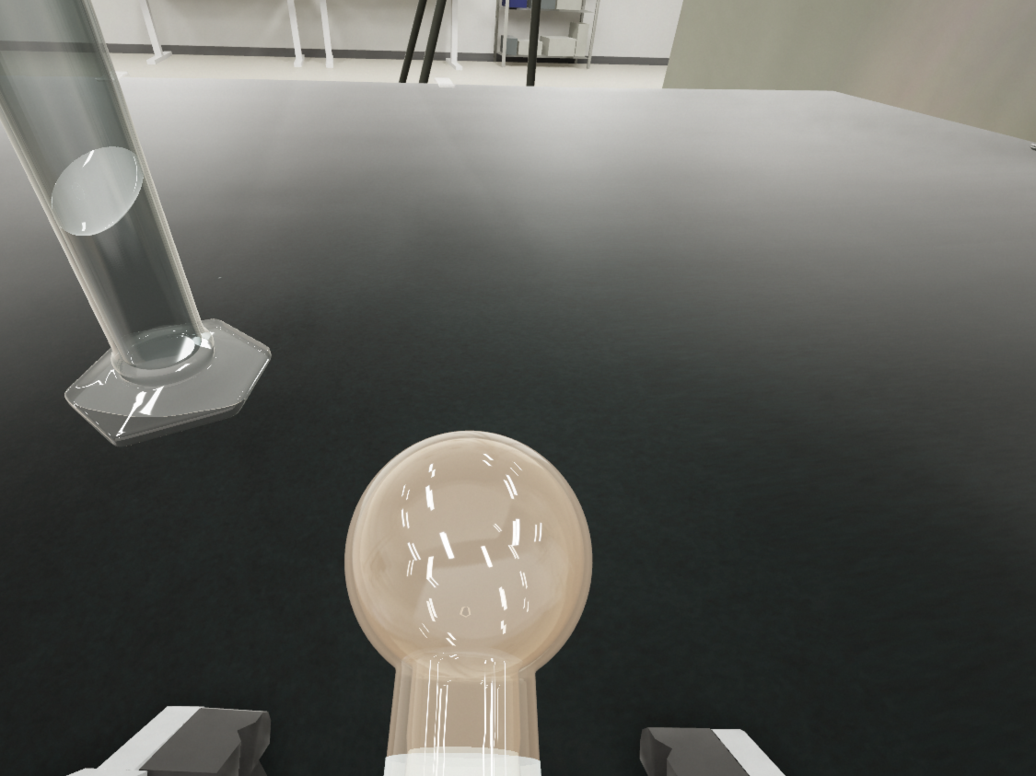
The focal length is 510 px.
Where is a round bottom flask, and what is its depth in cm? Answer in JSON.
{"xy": [460, 632], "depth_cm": 7.9}
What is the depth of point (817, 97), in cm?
72.9
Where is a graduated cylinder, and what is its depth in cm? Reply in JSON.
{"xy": [80, 186], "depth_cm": 12.5}
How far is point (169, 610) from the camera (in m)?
0.115
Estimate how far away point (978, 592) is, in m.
0.127
